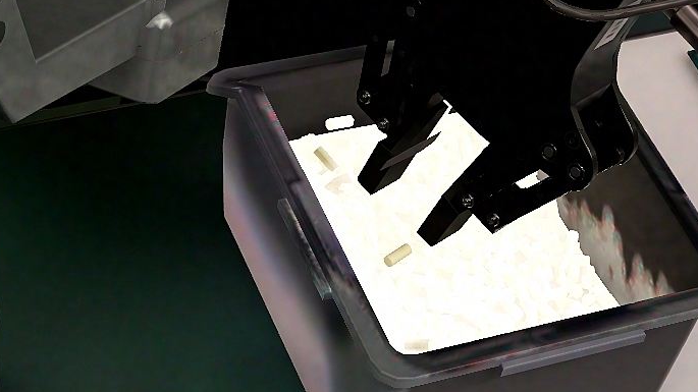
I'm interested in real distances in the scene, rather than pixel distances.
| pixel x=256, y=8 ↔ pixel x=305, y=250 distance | 24.0 inches |
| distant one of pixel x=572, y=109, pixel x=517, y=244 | pixel x=517, y=244 |
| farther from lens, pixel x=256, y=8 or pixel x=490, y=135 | pixel x=256, y=8 |
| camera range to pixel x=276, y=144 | 26.8 inches |
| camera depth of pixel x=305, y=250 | 25.9 inches |
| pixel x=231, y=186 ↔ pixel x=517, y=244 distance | 4.1 inches |
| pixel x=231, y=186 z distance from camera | 29.2 inches |
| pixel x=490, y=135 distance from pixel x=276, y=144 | 3.6 inches |
